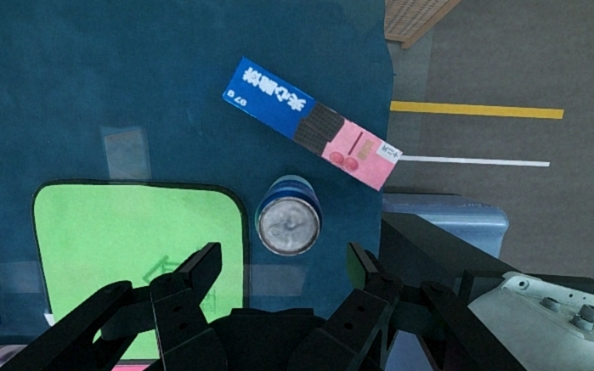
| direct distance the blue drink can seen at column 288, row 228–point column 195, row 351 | 12.5 centimetres. |
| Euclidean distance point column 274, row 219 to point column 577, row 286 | 46.6 centimetres. |
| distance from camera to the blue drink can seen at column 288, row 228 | 17.4 centimetres. |
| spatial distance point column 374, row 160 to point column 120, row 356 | 23.9 centimetres. |
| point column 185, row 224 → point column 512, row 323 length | 45.2 centimetres. |
